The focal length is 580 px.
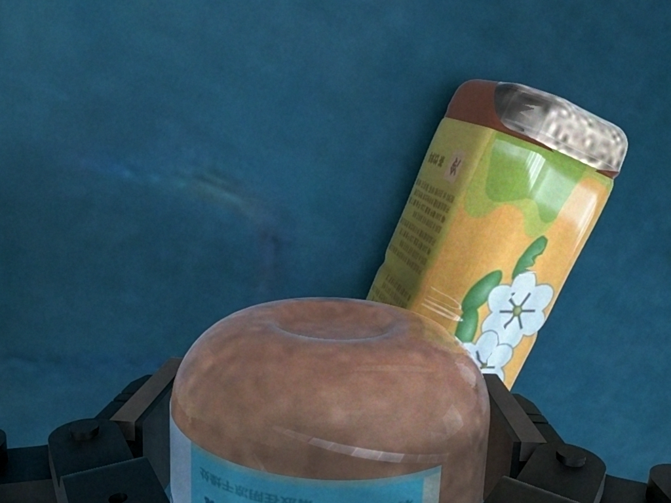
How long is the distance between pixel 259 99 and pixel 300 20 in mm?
33

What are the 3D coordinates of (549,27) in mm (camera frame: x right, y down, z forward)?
(91, -95, 245)

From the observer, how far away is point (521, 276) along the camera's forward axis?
205 millimetres

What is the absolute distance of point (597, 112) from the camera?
0.266 m

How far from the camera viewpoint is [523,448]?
112mm

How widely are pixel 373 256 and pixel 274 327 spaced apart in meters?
0.141

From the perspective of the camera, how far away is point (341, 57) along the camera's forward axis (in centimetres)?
22.4

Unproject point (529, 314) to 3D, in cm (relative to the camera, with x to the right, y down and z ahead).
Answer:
(7.1, 2.3, 21.2)

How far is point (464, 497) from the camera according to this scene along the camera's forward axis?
0.108 m

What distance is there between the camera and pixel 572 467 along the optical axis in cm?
10.2

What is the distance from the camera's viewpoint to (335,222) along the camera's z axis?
0.245 meters

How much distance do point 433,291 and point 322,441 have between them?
0.120 meters

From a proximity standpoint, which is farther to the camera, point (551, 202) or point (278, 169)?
point (278, 169)

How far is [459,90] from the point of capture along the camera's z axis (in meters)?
0.223

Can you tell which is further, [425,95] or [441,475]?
[425,95]

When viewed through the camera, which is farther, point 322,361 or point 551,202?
point 551,202

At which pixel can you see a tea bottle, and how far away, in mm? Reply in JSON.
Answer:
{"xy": [510, 162], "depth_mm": 194}

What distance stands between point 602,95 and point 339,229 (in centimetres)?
13.6
